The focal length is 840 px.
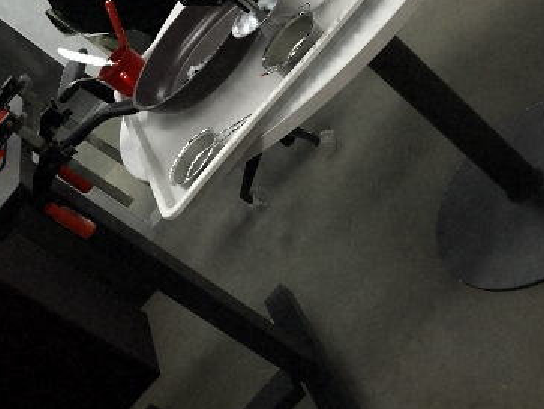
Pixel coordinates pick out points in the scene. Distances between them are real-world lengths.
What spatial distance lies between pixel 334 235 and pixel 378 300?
12.54 inches

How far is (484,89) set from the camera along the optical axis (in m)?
2.100

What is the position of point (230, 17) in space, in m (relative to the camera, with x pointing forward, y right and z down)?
(1.474, -0.074, -0.331)

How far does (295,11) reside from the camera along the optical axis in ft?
3.912

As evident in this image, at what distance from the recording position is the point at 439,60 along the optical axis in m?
2.327

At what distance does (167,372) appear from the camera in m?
2.476

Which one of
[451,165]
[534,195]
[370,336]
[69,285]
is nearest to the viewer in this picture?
[534,195]

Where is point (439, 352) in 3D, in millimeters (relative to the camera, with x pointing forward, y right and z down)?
(1719, 337, 297)

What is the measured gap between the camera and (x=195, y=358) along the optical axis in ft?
7.876

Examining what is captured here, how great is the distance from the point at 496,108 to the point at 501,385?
28.88 inches

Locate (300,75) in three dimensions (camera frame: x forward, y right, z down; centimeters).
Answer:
(110.5, 3.7, -17.0)

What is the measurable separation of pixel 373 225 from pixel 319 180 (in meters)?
0.360

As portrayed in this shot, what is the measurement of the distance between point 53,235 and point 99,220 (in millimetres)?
1180

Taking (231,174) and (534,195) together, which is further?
(231,174)

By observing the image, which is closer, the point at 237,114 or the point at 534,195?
the point at 237,114

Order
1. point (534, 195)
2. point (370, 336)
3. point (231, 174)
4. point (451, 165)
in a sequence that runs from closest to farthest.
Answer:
point (534, 195), point (370, 336), point (451, 165), point (231, 174)

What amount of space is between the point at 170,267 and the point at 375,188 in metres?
0.787

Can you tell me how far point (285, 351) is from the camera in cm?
174.5

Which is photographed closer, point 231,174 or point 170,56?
point 170,56

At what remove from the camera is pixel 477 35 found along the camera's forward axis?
226.0 centimetres

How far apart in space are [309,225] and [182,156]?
1159mm

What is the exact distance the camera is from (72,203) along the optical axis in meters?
1.490

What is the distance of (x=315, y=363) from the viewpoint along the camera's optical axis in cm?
178.8
